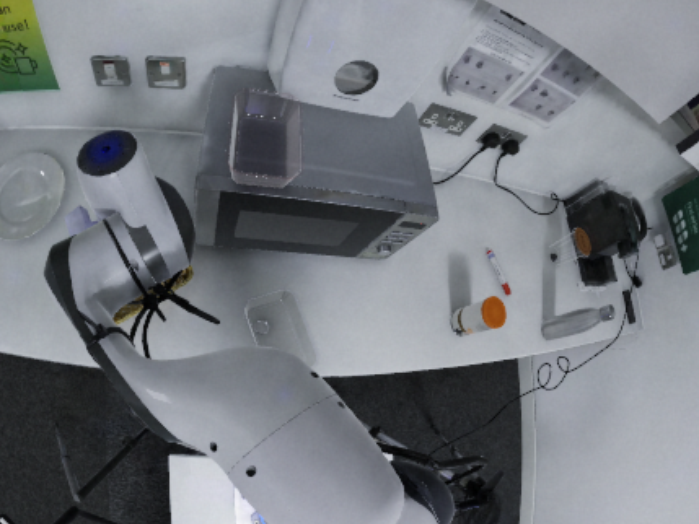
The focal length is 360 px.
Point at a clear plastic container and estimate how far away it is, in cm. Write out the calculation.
Location: (264, 161)
Edges: (226, 137), (303, 137)
Span in pixels = 303 − 226 = 77 px
Physical span ≈ 12.0 cm
Distance = focal length × physical span / span in pixels = 360 × 12.0 / 77 = 56.1 cm
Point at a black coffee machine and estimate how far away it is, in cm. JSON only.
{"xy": [616, 233], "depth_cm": 91.3}
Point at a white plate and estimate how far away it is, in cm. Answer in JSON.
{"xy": [25, 181], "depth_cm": 69.1}
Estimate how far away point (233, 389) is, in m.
0.234
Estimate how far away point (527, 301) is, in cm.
94.5
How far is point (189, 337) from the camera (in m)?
0.688
